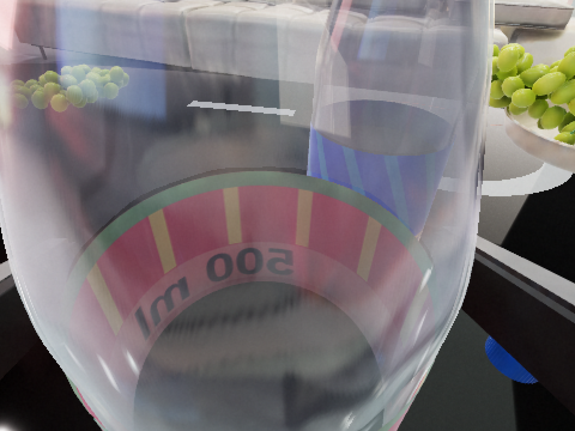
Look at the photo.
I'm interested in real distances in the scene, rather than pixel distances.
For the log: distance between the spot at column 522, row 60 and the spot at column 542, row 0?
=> 1.192 metres
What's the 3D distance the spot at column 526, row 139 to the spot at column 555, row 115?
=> 0.036 metres
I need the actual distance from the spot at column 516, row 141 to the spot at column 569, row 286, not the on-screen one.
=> 0.427 metres
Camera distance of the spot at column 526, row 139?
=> 0.386 metres
